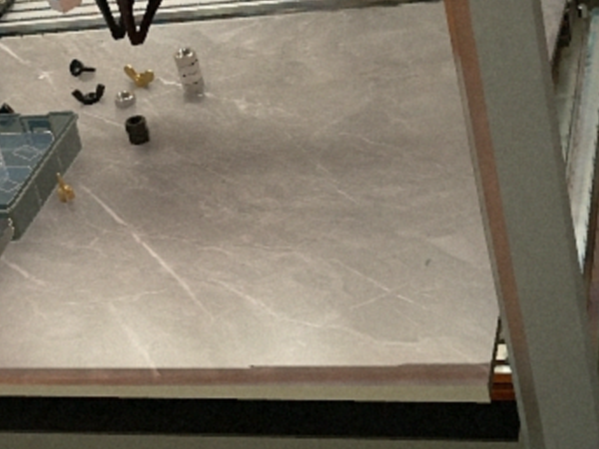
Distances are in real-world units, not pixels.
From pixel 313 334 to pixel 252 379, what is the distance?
76 mm

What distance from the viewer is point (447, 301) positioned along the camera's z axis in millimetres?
1416

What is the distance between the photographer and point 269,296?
147.4 centimetres

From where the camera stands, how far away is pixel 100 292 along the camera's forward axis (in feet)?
5.027

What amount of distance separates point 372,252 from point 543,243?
32.5 cm

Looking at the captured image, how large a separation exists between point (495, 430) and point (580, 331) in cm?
18.2

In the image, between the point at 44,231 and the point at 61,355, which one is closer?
the point at 61,355

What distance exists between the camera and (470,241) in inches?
58.60

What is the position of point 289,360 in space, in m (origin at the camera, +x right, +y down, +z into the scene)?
(-0.010, 0.120, 1.386)

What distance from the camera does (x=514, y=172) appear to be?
116.9 cm

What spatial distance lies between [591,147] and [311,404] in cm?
44.3

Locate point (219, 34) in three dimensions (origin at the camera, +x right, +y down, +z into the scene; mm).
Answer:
(-102, -242, 1977)

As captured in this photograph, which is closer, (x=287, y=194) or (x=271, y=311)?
(x=271, y=311)

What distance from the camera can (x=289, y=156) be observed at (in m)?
1.685

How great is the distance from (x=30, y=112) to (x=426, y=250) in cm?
62.3

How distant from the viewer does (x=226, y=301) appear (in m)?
1.480

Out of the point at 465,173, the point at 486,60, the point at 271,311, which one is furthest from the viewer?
the point at 465,173

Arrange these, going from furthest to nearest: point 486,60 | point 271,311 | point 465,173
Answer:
point 465,173, point 271,311, point 486,60

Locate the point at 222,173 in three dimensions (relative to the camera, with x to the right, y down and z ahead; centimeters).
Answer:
(-8.2, -5.4, 168.0)

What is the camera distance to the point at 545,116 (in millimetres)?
1140

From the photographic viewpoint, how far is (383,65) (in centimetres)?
182.1

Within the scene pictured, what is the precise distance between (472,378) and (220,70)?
2.272 feet
